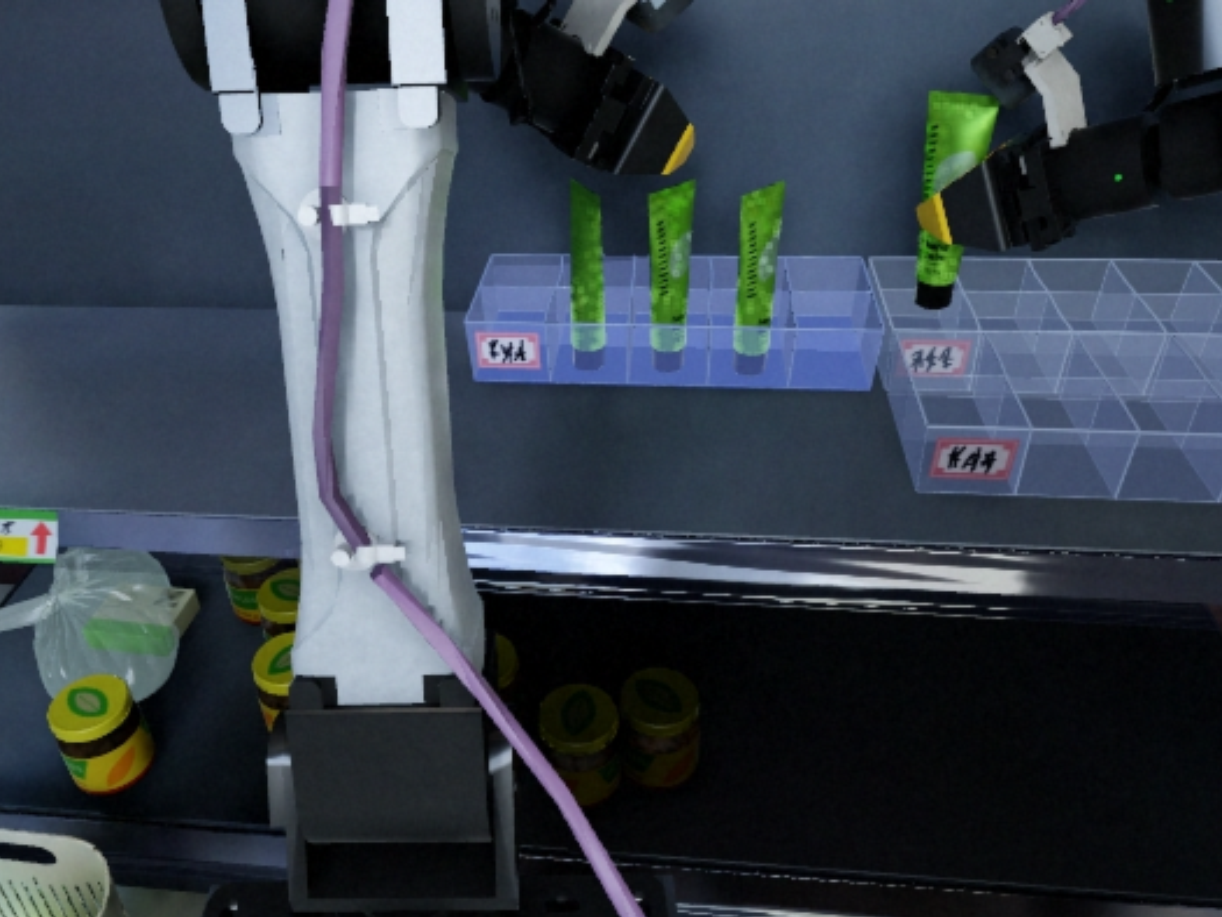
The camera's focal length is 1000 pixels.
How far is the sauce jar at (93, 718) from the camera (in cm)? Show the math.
Actual span: about 10.0 cm
Edge pixels: (75, 681), (128, 788)
Span in the image = sqrt((128 - 75)^2 + (788 - 681)^2) = 119 px
Depth = focal length * actual span / span in the image = 1000 * 10.0 / 119 = 84.0 cm
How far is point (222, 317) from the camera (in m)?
0.930
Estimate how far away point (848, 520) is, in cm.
64.9
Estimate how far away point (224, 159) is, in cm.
86.0
